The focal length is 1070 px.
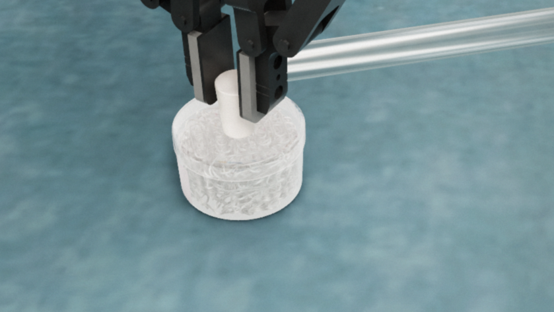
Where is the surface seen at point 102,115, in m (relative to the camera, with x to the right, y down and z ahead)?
(-0.093, -0.022, 0.567)

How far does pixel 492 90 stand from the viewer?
0.574 metres

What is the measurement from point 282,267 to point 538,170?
0.140 metres

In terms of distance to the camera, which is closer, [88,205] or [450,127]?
[88,205]

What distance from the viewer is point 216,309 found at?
0.457m

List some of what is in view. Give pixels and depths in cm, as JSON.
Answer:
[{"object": "clear jar", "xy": [218, 194], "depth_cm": 48.8}]

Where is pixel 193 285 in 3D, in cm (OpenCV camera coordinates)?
(-3.7, 5.7, 46.8)

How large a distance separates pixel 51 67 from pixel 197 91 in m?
0.156

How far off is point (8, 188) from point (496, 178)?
238 millimetres

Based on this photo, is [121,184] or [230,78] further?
[121,184]

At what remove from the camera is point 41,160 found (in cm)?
53.9

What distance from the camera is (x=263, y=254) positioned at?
48.2cm

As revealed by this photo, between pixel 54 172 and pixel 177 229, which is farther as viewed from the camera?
pixel 54 172

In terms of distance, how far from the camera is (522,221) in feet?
1.619

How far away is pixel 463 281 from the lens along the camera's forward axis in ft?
1.527

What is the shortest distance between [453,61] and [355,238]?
6.05 inches

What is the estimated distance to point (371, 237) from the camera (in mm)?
488

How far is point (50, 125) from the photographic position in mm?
561
